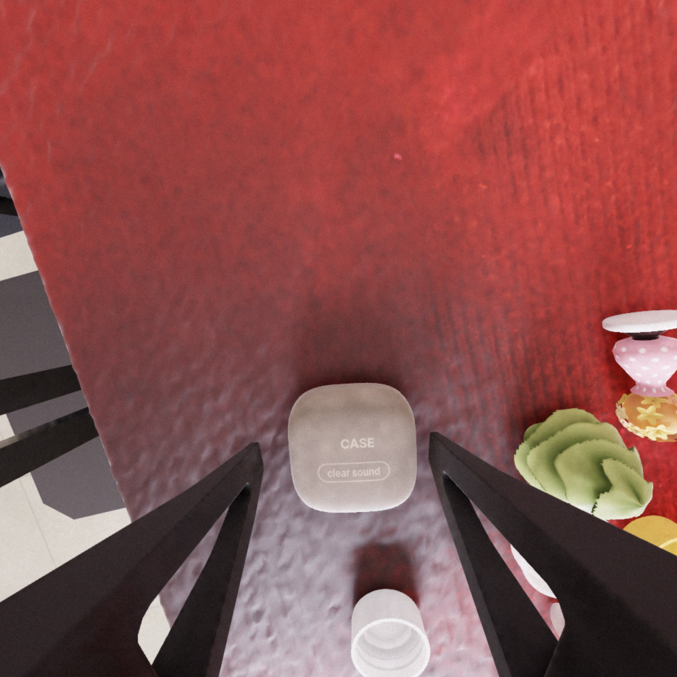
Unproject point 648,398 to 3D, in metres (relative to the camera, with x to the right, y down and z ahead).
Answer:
(0.119, 0.023, 0.100)

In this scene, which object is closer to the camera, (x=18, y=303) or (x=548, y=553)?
(x=548, y=553)

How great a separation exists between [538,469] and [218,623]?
116 mm

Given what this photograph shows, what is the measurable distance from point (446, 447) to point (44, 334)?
0.893m

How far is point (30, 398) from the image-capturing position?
0.415 metres

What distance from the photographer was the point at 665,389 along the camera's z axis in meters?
0.098

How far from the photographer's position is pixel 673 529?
11.1cm

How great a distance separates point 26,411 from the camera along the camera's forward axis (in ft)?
2.082

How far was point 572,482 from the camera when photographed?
91mm

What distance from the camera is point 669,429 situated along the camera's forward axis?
9.7cm

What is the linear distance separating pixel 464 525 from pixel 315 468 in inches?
2.02

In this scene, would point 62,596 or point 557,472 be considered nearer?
point 62,596

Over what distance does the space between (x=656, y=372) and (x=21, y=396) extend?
0.686m

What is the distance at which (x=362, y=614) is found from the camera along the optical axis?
0.393 ft

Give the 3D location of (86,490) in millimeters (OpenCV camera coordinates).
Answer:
(-631, 381, 657)

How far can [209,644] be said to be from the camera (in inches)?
2.64

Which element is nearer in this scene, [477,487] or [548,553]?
[548,553]
